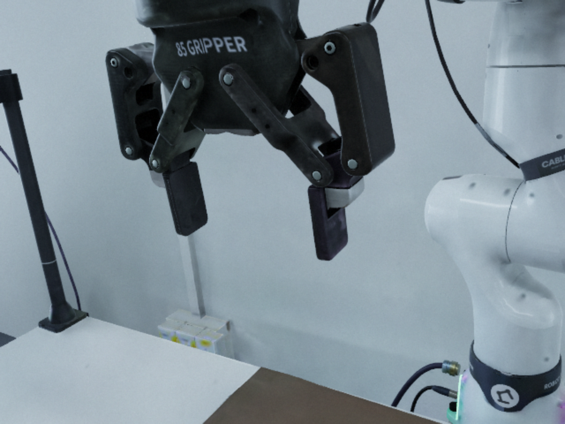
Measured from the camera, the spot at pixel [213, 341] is 1.65m away.
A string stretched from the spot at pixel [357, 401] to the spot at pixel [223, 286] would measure 0.98m.
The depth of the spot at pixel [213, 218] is 1.65m.
